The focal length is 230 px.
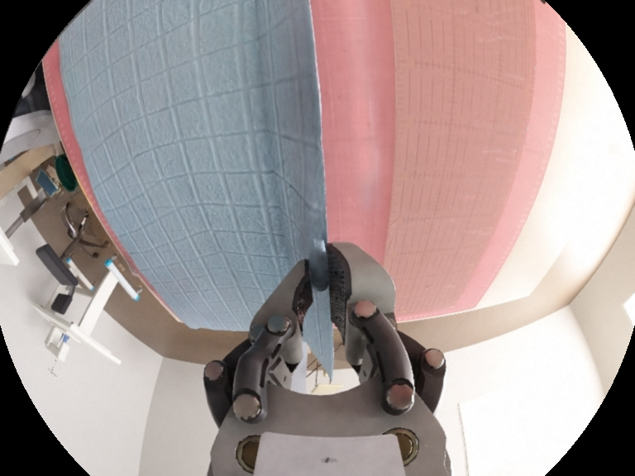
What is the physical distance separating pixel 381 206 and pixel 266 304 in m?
0.157

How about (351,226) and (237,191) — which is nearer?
(237,191)

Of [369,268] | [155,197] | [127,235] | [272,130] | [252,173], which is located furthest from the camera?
[127,235]

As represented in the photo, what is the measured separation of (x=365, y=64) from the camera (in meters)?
0.130

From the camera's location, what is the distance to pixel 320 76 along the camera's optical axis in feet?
0.451

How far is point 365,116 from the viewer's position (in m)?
0.157

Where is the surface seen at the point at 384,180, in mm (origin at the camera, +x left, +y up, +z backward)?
(-61, 52, -195)

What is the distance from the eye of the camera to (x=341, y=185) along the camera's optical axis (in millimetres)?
200

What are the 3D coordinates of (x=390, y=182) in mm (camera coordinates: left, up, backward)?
(-67, 51, -196)

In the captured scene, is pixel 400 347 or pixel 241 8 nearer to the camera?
pixel 400 347

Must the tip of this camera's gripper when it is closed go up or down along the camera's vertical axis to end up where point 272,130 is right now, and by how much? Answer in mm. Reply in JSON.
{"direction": "up", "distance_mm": 86}

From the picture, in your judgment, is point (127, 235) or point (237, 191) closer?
point (237, 191)

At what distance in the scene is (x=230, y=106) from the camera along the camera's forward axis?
5.42 inches

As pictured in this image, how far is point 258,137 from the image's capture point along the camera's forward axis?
15.2 cm

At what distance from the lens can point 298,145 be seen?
0.113 metres

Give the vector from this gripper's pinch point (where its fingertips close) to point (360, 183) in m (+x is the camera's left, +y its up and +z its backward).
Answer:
(-0.038, 0.063, -0.067)

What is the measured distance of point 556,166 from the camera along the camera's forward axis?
0.161 m

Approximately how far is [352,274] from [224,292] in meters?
0.274

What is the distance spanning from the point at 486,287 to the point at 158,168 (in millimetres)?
498

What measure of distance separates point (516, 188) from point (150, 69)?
0.387 meters

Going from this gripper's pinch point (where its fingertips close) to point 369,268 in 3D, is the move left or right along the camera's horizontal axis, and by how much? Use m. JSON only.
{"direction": "right", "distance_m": 0.019}

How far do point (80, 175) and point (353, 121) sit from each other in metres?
0.341

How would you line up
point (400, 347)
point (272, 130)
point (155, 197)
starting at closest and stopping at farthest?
point (400, 347) → point (272, 130) → point (155, 197)

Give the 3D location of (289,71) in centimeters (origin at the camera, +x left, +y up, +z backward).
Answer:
(1.4, 8.2, -9.0)

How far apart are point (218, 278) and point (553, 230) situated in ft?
1.741

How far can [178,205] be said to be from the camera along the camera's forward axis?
206 millimetres

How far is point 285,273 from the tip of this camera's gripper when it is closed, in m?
0.127
